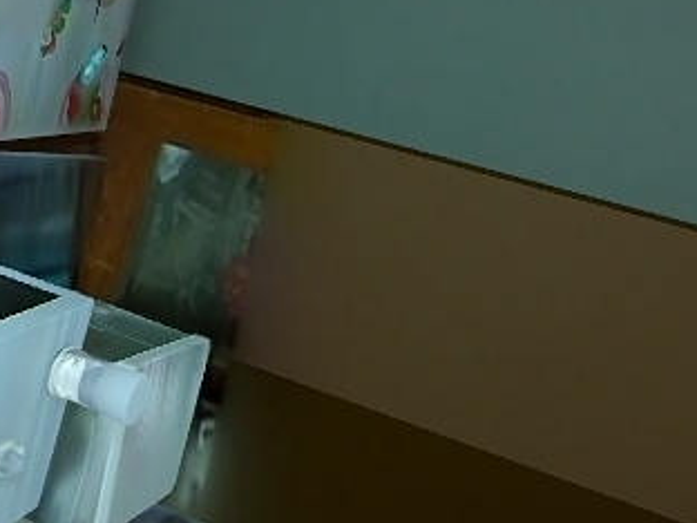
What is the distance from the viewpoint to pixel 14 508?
141.8cm

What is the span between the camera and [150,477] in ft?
5.779

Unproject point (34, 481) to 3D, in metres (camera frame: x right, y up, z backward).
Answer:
(-0.416, -0.292, -1.453)

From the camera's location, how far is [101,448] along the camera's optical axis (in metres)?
1.552

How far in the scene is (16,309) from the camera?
1.344 m

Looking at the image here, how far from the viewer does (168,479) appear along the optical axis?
1.853 meters

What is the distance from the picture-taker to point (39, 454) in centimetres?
144.1

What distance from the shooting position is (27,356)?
132.3 centimetres

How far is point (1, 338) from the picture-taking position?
1.246 metres

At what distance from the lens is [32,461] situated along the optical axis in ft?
4.682
